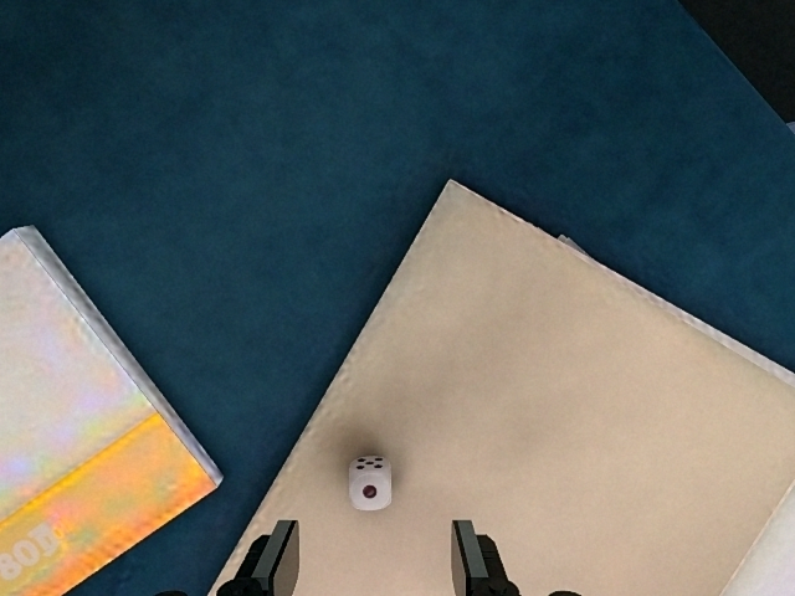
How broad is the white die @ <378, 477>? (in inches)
About 0.7 inches across.
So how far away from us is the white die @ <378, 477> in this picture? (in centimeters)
The depth is 22.8 centimeters.
